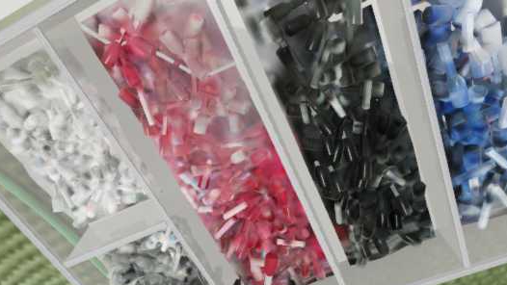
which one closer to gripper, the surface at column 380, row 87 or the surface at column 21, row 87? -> the surface at column 380, row 87
